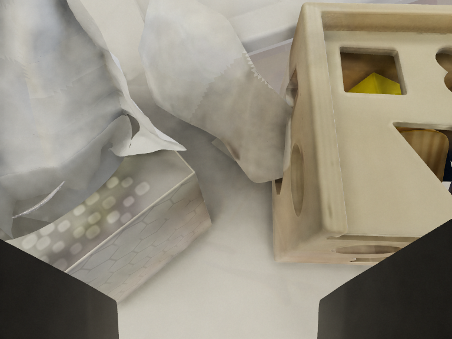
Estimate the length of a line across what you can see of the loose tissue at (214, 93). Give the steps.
True span ≈ 15.1 cm
Edges: (148, 3), (276, 178)
Apparent span = sqrt((276 - 148)^2 + (178 - 3)^2) = 217 px
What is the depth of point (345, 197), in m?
0.14
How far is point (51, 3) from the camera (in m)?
0.09
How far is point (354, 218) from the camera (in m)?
0.13
